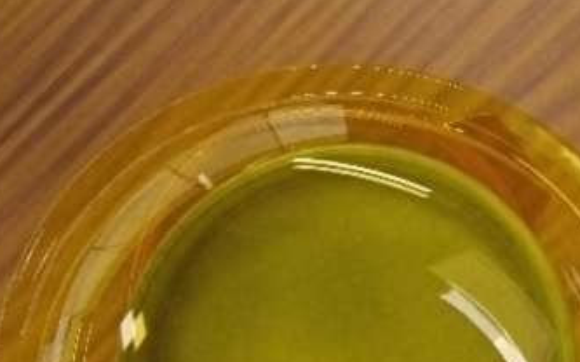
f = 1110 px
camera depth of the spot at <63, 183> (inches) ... 9.8
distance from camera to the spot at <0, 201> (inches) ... 9.9
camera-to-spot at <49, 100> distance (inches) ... 9.8
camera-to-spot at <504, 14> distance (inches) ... 9.8
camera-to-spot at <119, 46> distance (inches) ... 9.8
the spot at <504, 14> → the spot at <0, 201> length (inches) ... 4.7
